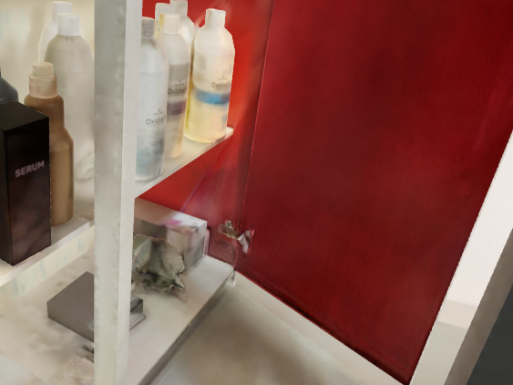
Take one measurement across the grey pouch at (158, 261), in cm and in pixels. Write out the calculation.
True span: about 11.2 cm
Edge pixels: (157, 287), (159, 239)
Apparent span = sqrt((159 - 157)^2 + (287 - 239)^2) = 48 px
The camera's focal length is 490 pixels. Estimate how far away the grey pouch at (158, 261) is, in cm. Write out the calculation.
Depth = focal length * true span / apparent span = 490 * 11.2 / 48 = 114.3 cm
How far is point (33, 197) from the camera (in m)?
0.592
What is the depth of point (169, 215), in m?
1.223
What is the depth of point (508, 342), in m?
0.650
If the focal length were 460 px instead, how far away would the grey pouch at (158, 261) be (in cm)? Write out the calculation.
Depth = focal length * true span / apparent span = 460 * 11.2 / 48 = 107.3 cm
